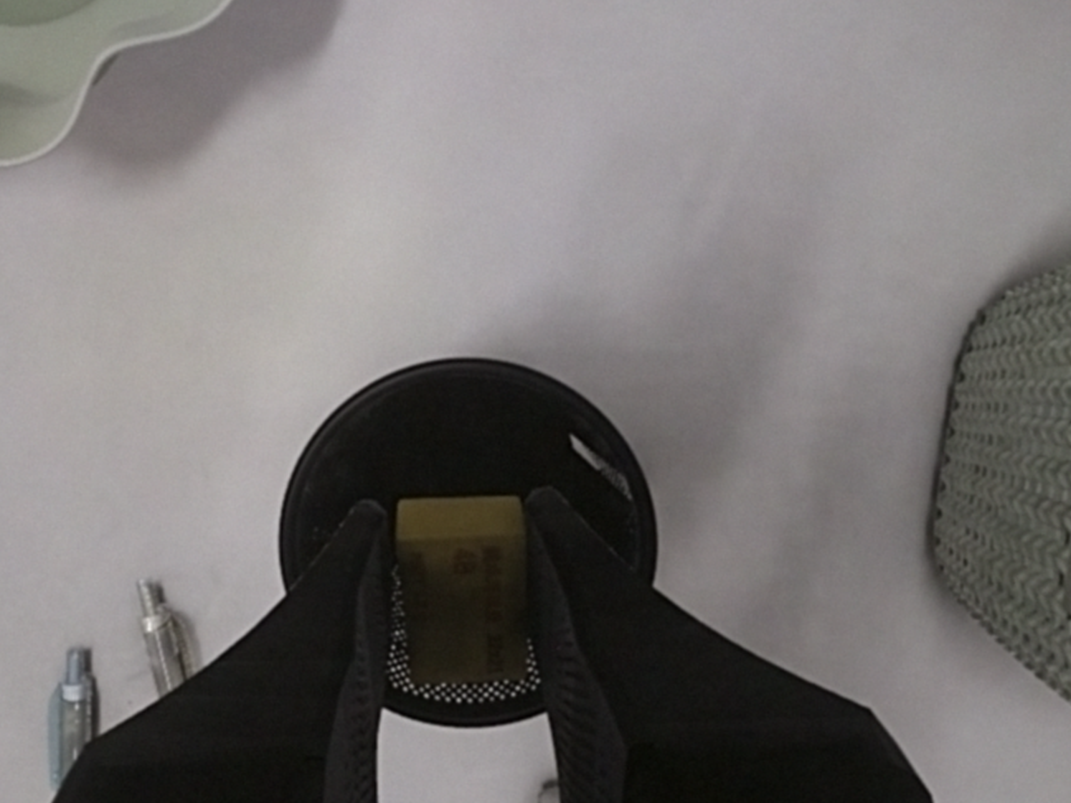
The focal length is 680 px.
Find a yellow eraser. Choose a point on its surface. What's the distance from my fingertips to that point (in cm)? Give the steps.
Where the fingertips would meet: pixel (461, 540), depth ≈ 12.3 cm
Yellow eraser: pixel (474, 543), depth ≈ 10.8 cm
Ahead = object depth - fingertip depth = 10.8 - 12.3 = -1.5 cm
Right of the fingertips ≈ 0.2 cm
Down from the fingertips ≈ -0.2 cm
Total distance = √(ahead² + right² + down²) = √((-1.5)² + 0.2² + (-0.2)²) = 1.5 cm
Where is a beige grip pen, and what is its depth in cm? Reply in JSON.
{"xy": [155, 615], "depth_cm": 25.0}
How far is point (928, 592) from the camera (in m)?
0.249
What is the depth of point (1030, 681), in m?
0.251
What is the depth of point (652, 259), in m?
0.240
